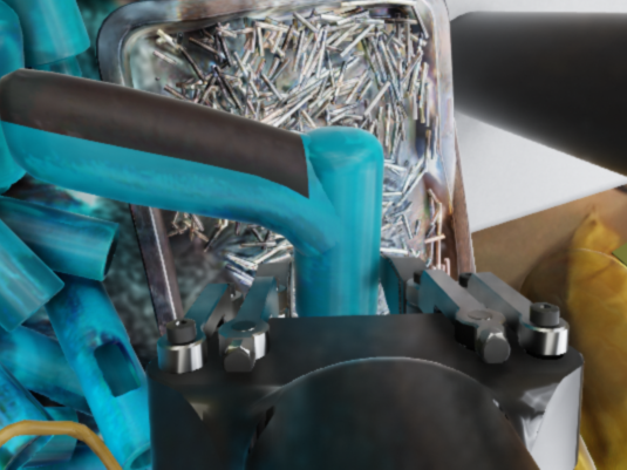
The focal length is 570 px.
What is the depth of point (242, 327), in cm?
12.3
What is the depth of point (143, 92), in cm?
18.5
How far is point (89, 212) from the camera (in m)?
0.298
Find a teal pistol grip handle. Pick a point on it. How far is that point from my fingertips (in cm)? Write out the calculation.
Where the fingertips would meet: at (334, 261), depth ≈ 23.7 cm
Teal pistol grip handle: at (141, 156), depth ≈ 17.7 cm
Forward = object depth - fingertip depth = 17.7 - 23.7 = -6.0 cm
Right of the fingertips ≈ -6.1 cm
Down from the fingertips ≈ -4.0 cm
Total distance = √(forward² + right² + down²) = √((-6.0)² + (-6.1)² + (-4.0)²) = 9.4 cm
